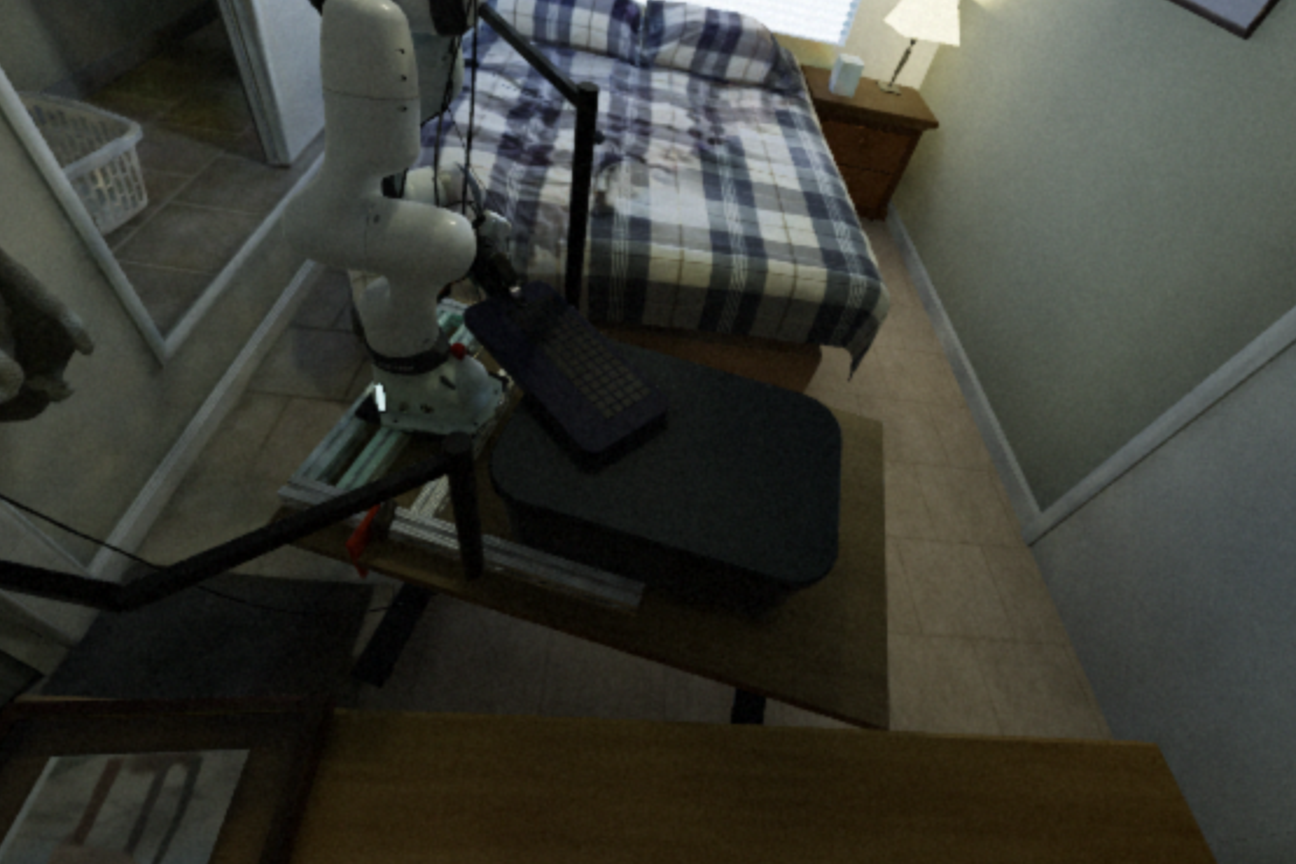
Physically, the pillow at (697, 50) is about 0.65 metres in length.
Of the keyboard and the black container, the more remote from the camera is the keyboard.
Looking at the laundry basket and the pillow at (697, 50), the one further back is the pillow.
